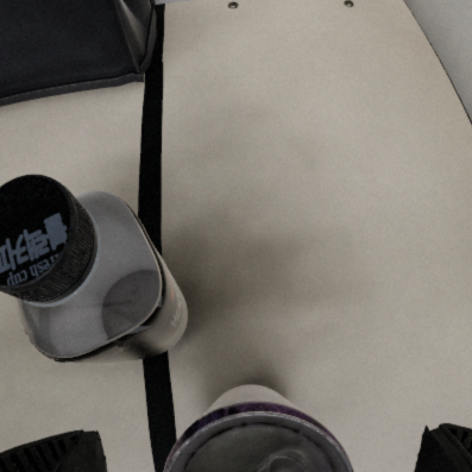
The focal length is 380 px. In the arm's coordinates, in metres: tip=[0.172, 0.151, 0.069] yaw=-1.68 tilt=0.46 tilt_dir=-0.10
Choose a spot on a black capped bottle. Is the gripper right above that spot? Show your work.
Black capped bottle: at (112, 304)
Where the gripper would land: (255, 416)
Gap right in the image: about -0.054 m
Gap up in the image: about 0.053 m
Image right, in the arm's axes = (cos(yaw), sin(yaw)) = (cos(-1.68), sin(-1.68)) = (-0.109, -0.994)
Image up, in the arm's axes = (-sin(yaw), cos(yaw)) = (0.994, -0.109)
Move = gap right * image right + gap up * image up = -0.054 * (-0.109, -0.994) + 0.053 * (0.994, -0.109) = (0.059, 0.048) m
New position = tip + move = (0.172, 0.151) + (0.059, 0.048) = (0.231, 0.199) m
Length of the move = sqrt(0.059^2 + 0.048^2) = 0.076 m
Lined up (within 0.02 m)? 0.076 >= 0.02, so no
